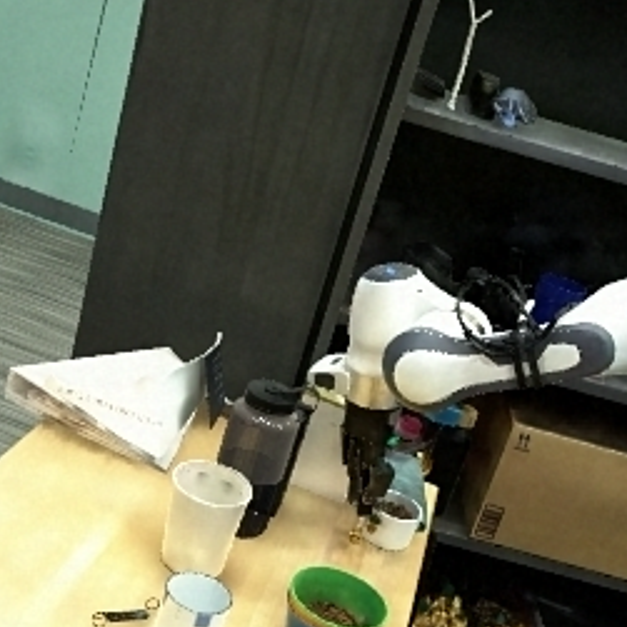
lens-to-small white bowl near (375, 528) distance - 5ft
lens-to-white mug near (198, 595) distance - 4ft
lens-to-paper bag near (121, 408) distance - 5ft
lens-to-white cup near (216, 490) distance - 4ft
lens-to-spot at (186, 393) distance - 5ft
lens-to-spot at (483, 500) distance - 7ft
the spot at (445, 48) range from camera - 7ft
